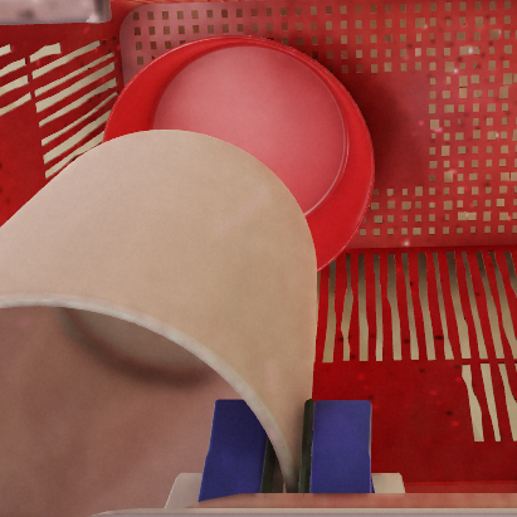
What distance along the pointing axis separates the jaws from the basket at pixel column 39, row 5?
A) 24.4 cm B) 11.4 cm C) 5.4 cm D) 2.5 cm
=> B
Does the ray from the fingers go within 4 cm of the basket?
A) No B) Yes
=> A
